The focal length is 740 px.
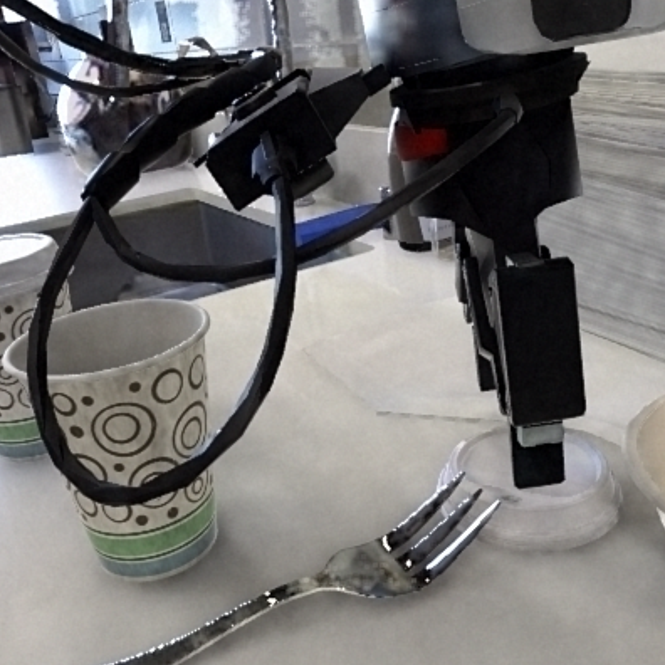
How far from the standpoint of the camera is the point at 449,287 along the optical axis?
67.2cm

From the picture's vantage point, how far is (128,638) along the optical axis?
0.31 meters

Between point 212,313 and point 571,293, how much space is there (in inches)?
18.39

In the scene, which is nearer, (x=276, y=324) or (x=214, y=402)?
(x=276, y=324)

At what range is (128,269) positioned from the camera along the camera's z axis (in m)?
1.26

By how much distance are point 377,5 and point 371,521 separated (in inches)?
9.16

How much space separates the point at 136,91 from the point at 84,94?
109.2 cm

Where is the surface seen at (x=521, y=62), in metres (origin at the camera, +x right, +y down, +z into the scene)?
(0.066, -0.094, 0.264)

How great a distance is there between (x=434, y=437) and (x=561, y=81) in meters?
0.23

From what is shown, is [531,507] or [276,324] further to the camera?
[531,507]

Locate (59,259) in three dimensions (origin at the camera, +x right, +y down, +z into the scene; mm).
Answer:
(-80, -21, 218)

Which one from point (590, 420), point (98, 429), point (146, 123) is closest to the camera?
point (146, 123)

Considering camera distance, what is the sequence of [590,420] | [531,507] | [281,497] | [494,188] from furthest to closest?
1. [590,420]
2. [281,497]
3. [531,507]
4. [494,188]

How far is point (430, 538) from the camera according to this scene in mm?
334

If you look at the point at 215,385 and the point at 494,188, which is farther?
the point at 215,385

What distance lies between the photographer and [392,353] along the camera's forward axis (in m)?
0.55

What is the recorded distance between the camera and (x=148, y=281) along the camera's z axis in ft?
4.21

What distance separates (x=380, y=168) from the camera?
3.067ft

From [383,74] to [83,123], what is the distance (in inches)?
48.52

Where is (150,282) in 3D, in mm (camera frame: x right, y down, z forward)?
(-315, -83, 1286)

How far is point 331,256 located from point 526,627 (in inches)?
26.31

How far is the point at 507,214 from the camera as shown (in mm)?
278

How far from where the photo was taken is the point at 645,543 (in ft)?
1.08
